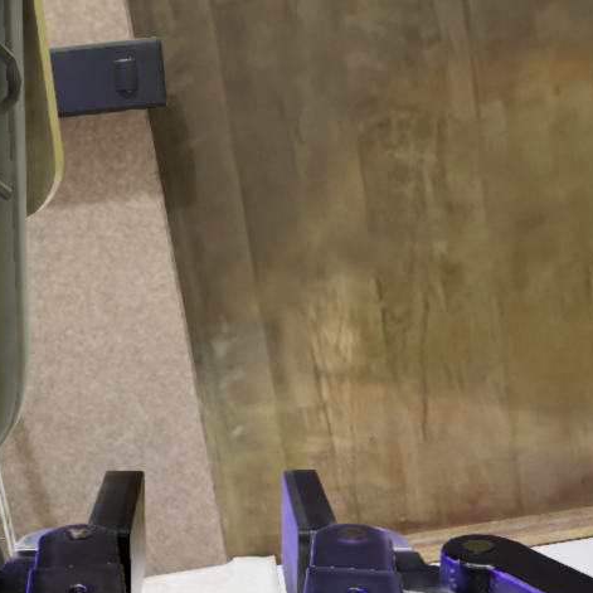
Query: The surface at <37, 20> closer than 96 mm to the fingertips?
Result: No
